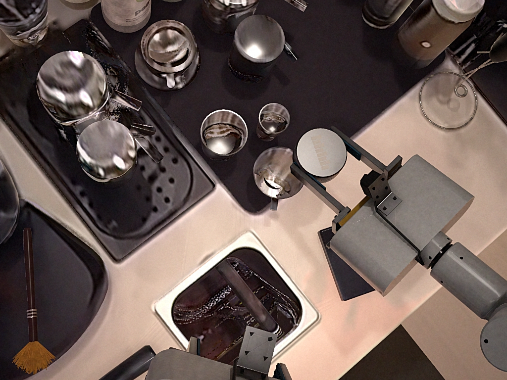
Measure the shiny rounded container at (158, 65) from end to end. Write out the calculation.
True size ≈ 9.8 cm
Endpoints: (153, 88), (185, 25)
Size in the image = √((185 - 153)² + (88 - 25)²) = 71 px
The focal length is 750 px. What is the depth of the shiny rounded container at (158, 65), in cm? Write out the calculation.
Depth = focal length × true size / size in the image = 750 × 9.8 / 71 = 103.5 cm
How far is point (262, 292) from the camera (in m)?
1.167
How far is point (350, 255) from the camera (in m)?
0.877
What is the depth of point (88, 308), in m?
0.978
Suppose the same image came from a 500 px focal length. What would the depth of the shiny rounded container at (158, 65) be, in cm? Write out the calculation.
Depth = focal length × true size / size in the image = 500 × 9.8 / 71 = 69.0 cm
